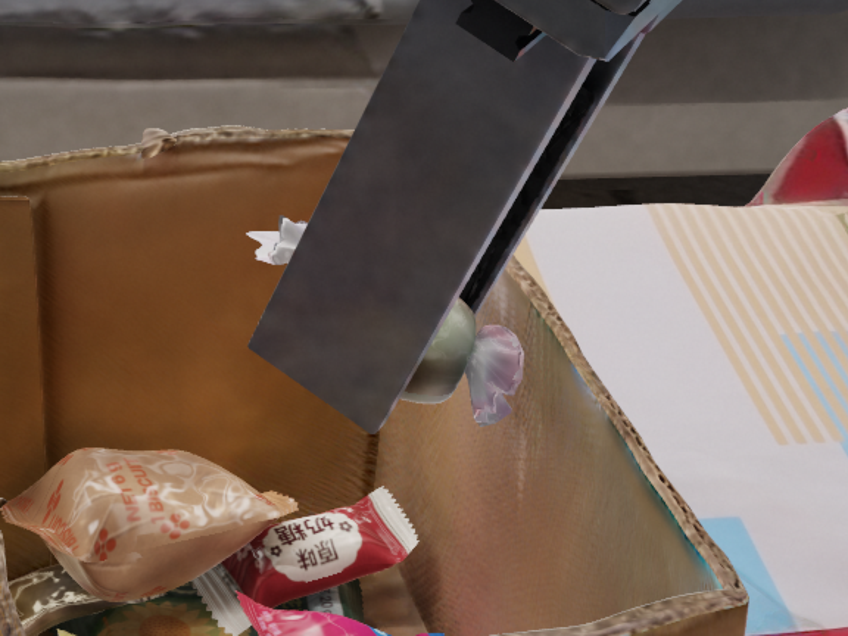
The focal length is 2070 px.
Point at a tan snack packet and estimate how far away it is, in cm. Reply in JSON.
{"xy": [109, 499], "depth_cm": 57.7}
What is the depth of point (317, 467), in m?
0.66
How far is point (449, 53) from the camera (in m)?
0.28
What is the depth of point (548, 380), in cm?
52.9
